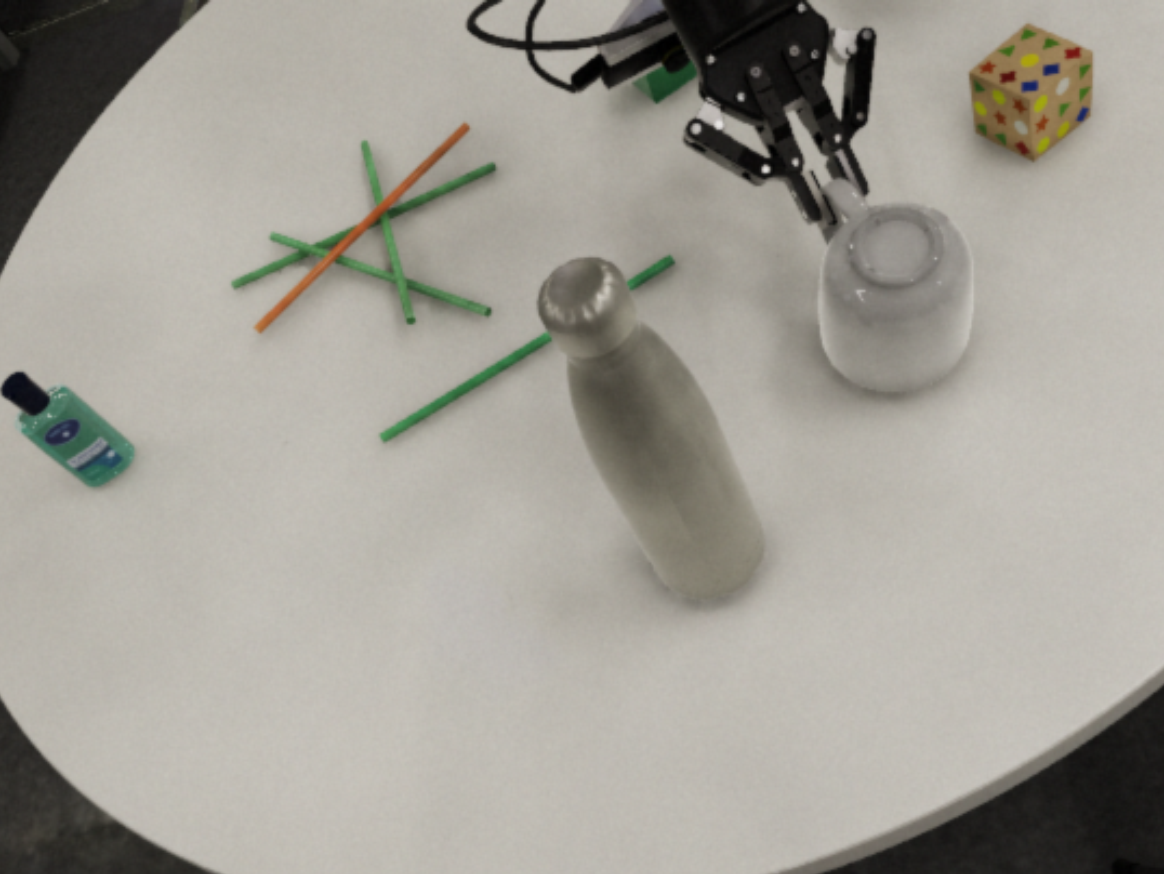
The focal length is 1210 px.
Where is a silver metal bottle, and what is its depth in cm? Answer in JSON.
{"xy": [708, 537], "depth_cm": 66.5}
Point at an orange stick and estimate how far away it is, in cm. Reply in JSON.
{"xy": [418, 171], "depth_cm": 100.6}
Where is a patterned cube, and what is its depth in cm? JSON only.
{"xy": [1009, 91], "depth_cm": 78.2}
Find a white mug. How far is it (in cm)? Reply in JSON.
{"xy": [877, 280], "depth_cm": 67.8}
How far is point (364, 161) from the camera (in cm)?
108.4
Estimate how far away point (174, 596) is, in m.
0.890
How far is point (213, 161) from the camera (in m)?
1.172
